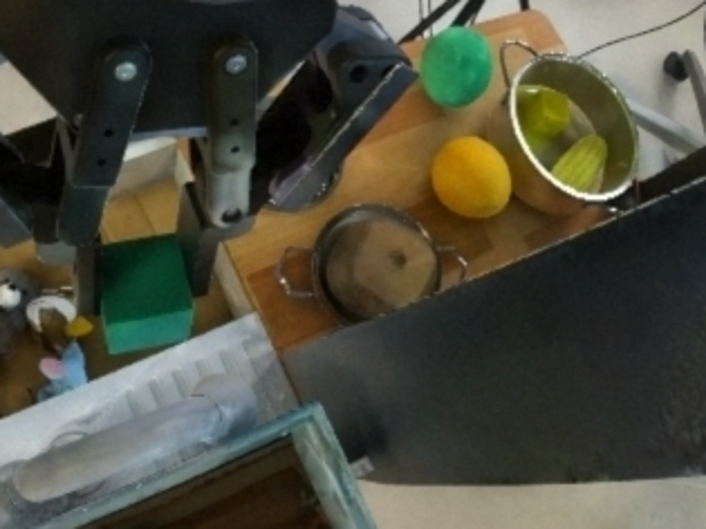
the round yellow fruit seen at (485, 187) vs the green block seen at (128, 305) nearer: green block
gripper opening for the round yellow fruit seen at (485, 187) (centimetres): 6.1
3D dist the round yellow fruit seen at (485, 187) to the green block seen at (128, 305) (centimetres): 35.5
